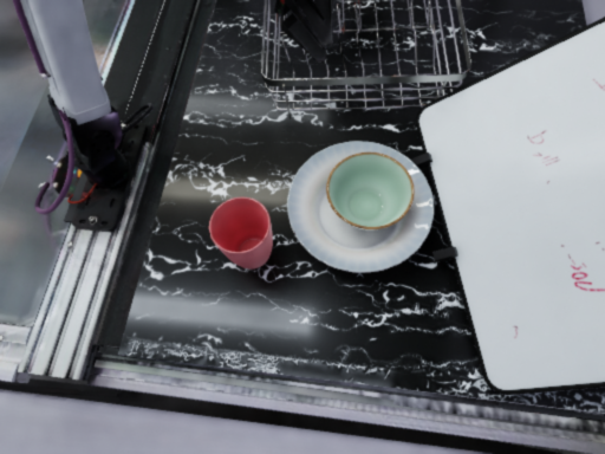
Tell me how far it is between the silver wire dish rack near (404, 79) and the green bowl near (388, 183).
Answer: 15.1cm
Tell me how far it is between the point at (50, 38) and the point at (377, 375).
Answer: 55.5cm
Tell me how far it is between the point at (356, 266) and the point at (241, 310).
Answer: 17.4cm
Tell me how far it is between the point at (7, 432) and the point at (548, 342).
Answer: 53.4cm
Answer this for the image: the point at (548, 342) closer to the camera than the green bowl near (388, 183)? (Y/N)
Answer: Y
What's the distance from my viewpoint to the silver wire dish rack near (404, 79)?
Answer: 61.5cm
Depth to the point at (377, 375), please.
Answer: 56.1cm
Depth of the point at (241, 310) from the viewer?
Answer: 60.5cm
